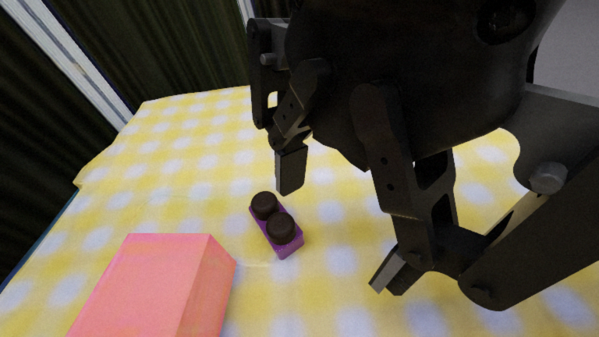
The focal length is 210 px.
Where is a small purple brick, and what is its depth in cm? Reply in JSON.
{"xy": [274, 234], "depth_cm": 18.8}
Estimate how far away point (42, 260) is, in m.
0.235
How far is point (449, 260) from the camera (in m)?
0.072
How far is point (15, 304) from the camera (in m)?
0.205
